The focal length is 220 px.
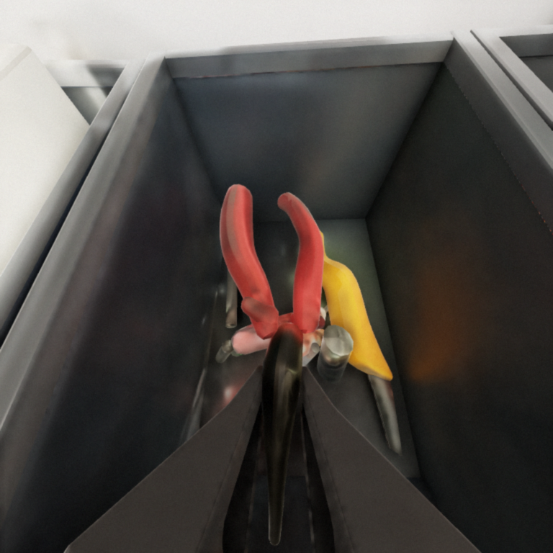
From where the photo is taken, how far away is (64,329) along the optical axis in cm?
5.4

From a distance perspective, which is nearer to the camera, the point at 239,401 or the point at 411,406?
the point at 239,401

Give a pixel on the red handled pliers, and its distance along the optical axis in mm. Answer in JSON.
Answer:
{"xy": [248, 271], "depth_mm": 104}

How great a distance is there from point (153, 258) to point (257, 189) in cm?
10.8

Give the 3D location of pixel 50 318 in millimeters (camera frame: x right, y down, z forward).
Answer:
(-53, 10, 51)

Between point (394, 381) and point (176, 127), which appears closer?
point (176, 127)

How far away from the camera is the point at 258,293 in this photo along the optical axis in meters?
0.098

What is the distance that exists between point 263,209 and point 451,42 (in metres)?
0.139

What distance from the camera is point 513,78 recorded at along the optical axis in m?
0.080

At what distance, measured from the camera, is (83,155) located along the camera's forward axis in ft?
0.250

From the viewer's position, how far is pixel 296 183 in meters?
0.167

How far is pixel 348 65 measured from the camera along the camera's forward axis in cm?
10.3

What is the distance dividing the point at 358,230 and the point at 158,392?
0.188 metres

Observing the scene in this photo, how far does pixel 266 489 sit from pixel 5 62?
20.7cm

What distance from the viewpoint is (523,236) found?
6.9 cm

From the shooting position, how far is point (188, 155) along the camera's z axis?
0.126 metres

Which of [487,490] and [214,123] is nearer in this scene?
[487,490]

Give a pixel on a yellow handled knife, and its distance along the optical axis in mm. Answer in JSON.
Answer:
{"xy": [365, 345], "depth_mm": 137}

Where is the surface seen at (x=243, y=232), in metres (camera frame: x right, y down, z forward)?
(-0.018, -0.024, 0.116)
